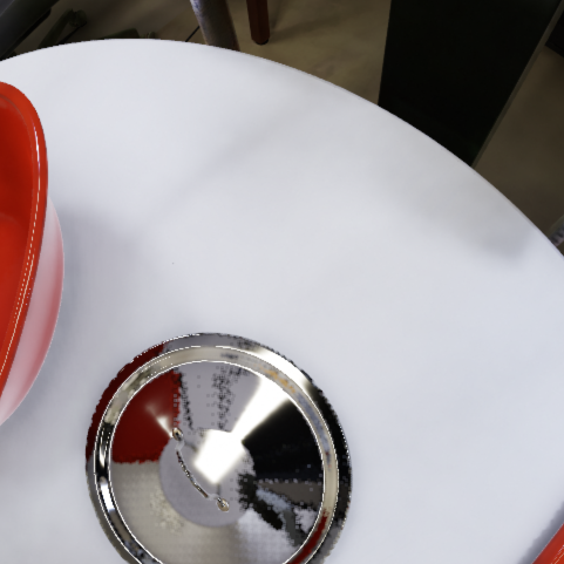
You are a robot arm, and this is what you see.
[INFO] estimated depth of the silver lid located at [205, 486]: 13.3 cm
[INFO] distance from camera to the surface at [325, 111]: 17.0 cm
[INFO] 3D dist the silver lid located at [205, 486] to the surface at [453, 276]: 11.3 cm
[INFO] the surface at [129, 518] depth from viewpoint: 13.6 cm
